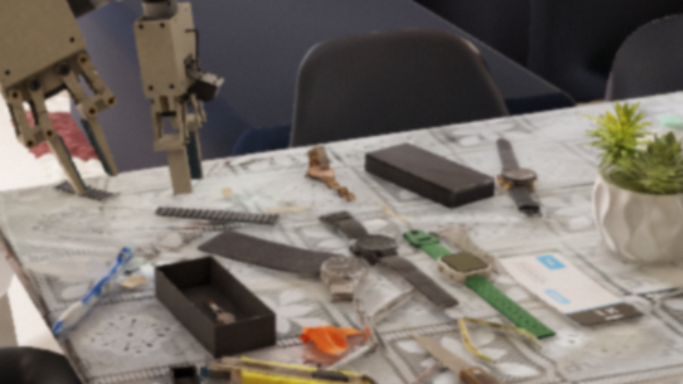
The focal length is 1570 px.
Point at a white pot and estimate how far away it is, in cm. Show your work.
Pixel: (641, 200)
Opposite edges: (644, 110), (658, 262)
Span in the image = sqrt((658 - 644)**2 + (262 - 110)**2) = 153 px
Real span ~ 15.8 cm
Distance from the camera = focal length * real span / span in the image = 1570 * 15.8 / 153 = 162.1 cm
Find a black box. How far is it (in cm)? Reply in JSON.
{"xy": [250, 317], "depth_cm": 147.6}
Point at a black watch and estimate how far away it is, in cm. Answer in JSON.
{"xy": [386, 254], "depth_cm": 160.6}
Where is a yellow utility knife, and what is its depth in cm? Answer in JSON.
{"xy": [253, 375], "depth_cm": 135.4}
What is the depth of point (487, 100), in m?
2.223
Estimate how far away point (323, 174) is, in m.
1.826
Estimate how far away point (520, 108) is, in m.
3.065
